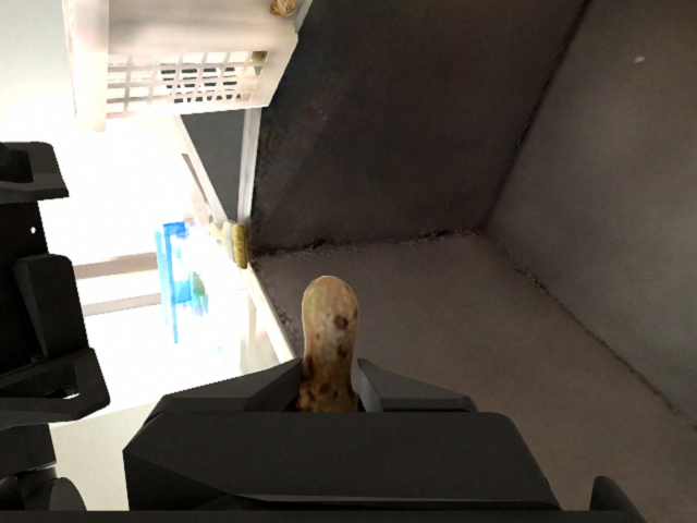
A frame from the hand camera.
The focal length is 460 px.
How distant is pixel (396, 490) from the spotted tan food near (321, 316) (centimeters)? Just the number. 7.8
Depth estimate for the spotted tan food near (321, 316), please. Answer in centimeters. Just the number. 14.5
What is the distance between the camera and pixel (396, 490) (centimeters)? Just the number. 7.0
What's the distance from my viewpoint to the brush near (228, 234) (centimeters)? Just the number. 58.3
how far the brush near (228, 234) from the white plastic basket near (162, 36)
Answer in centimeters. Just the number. 28.5
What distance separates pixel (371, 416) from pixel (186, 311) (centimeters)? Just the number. 191.2
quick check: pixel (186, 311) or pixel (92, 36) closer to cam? pixel (92, 36)
